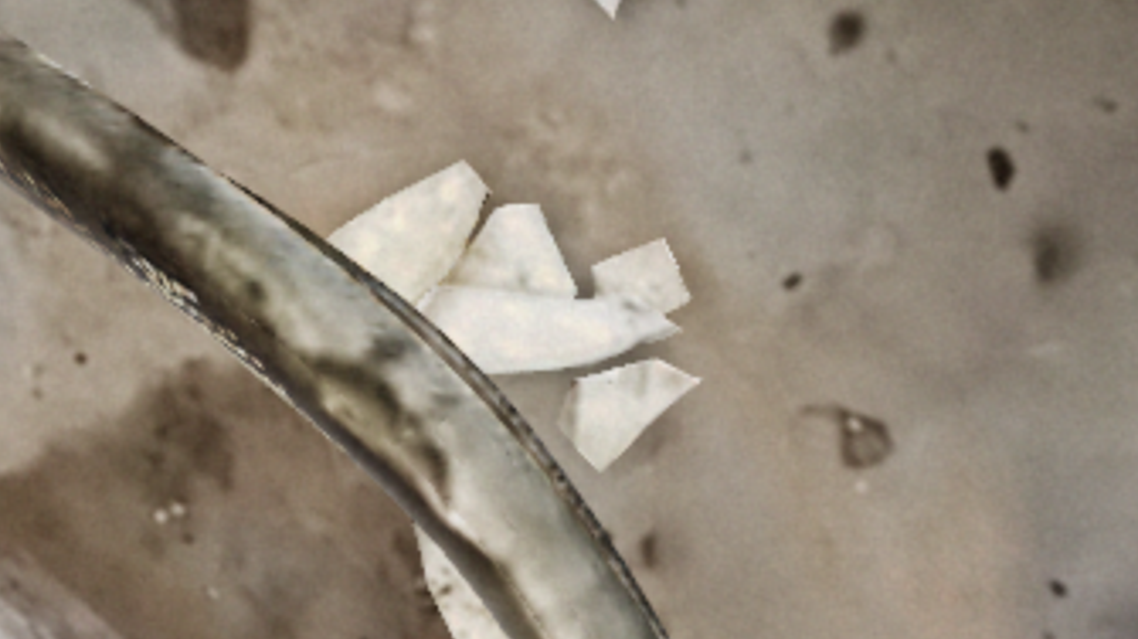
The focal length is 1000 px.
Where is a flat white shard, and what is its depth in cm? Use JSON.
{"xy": [609, 402], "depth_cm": 22.2}
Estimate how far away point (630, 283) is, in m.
0.218
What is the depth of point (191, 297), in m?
0.071
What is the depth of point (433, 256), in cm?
21.9
